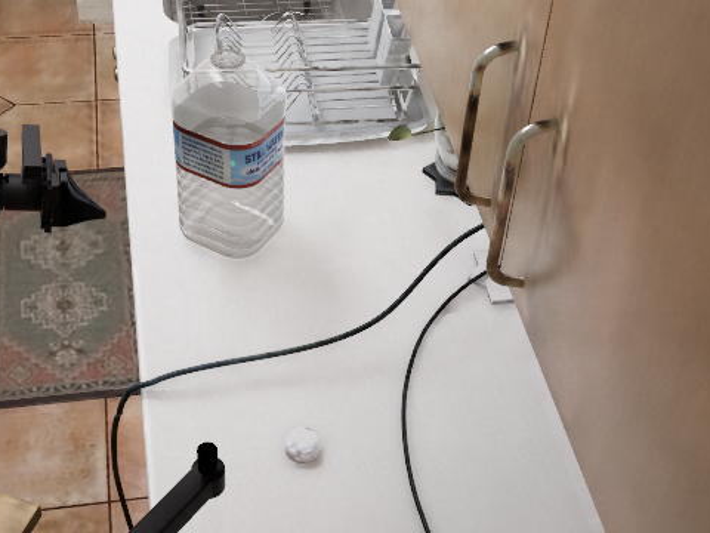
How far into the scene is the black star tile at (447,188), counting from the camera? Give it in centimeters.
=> 177.3
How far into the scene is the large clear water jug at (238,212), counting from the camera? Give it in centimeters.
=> 157.4
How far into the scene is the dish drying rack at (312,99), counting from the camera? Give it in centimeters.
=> 184.3
